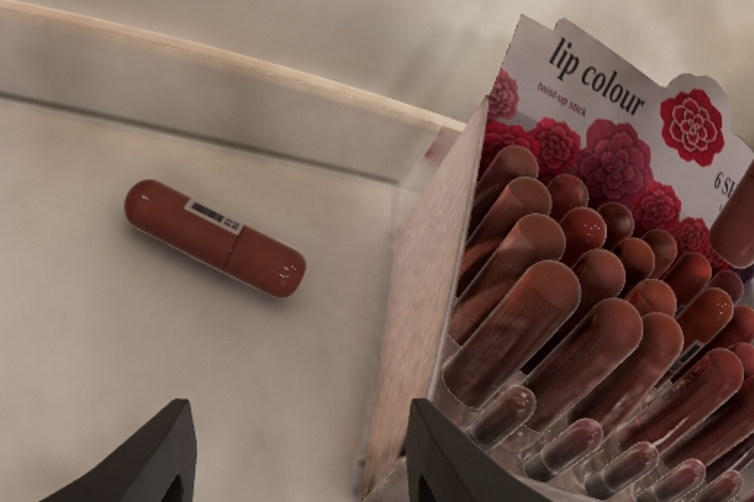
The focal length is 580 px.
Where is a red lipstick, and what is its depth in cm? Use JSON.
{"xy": [687, 407], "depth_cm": 19.0}
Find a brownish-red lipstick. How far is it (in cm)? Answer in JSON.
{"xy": [594, 333], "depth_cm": 17.6}
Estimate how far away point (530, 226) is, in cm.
19.9
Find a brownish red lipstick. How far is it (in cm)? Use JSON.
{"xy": [553, 302], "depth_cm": 17.0}
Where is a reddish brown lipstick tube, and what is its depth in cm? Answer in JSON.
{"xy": [220, 245], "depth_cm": 22.2}
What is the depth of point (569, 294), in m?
0.170
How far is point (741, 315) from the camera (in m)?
0.235
